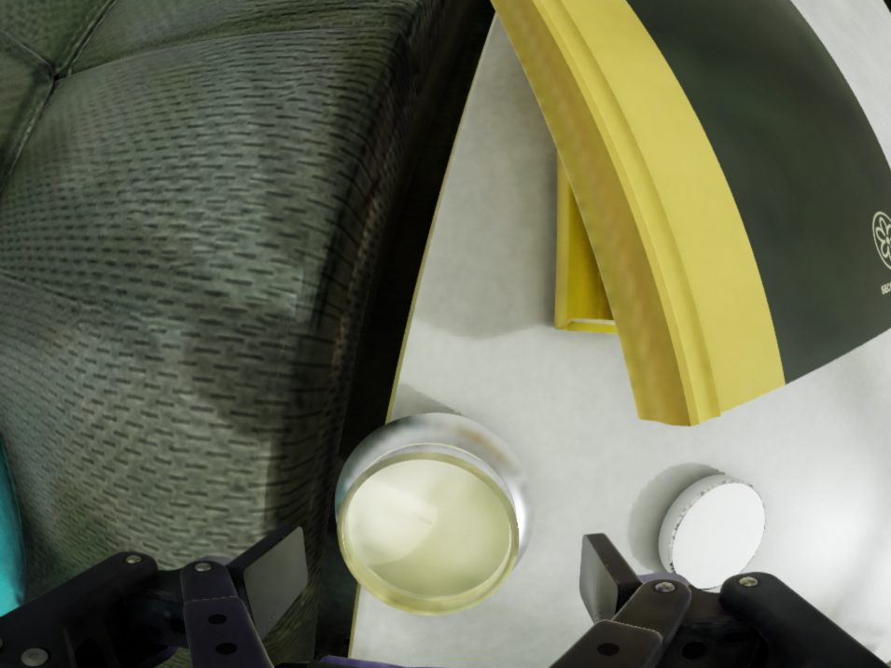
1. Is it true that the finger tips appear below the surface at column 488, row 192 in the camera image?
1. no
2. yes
2
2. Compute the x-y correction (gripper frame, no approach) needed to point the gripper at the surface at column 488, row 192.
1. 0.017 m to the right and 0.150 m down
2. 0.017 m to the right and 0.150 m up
2
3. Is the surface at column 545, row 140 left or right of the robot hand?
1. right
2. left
1
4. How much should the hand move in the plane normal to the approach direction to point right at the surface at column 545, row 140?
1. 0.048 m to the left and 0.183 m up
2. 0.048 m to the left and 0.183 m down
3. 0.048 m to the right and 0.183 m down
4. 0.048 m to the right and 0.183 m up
4
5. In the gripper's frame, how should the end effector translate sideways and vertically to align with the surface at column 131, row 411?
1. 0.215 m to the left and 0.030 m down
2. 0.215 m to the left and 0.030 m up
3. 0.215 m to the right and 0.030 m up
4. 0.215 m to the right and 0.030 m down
2
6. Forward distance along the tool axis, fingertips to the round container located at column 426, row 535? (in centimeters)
1.3 cm
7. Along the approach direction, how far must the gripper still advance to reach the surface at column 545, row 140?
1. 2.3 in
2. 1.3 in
1
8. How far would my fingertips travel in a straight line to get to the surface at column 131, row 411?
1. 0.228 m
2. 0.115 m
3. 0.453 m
1
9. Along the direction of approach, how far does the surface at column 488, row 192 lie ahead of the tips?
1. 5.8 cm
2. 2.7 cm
1
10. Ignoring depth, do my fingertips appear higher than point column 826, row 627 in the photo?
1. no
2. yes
2
